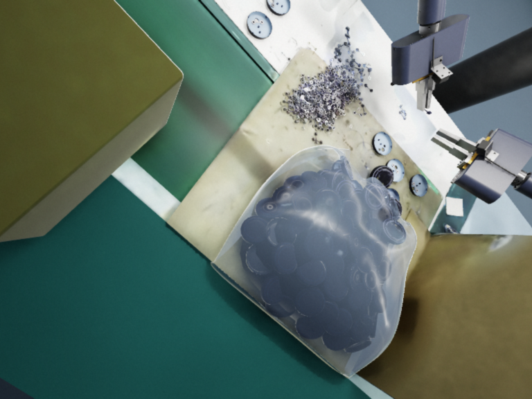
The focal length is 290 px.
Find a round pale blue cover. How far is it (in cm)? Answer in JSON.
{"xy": [261, 31], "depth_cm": 70.0}
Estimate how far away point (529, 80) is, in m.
0.846
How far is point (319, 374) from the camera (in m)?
0.684
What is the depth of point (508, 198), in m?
1.008
